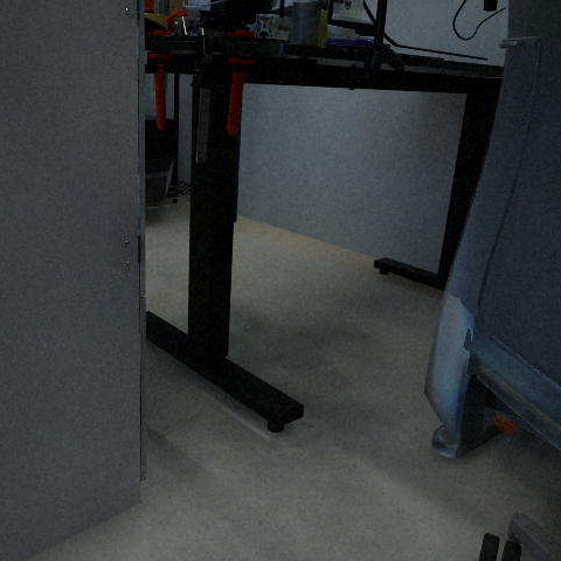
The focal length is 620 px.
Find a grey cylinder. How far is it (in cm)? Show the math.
Pixel: (307, 13)
Edges: (292, 23), (320, 24)
Apparent span = √((320 − 292)² + (24 − 23)²) = 28 px
Physical span ≈ 4.3 cm
Distance = focal length × physical span / apparent span = 620 × 4.3 / 28 = 95.2 cm
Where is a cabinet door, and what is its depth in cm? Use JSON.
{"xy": [142, 159], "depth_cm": 83.9}
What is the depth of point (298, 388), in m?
1.408
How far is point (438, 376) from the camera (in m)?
0.526
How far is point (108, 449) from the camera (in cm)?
93.7
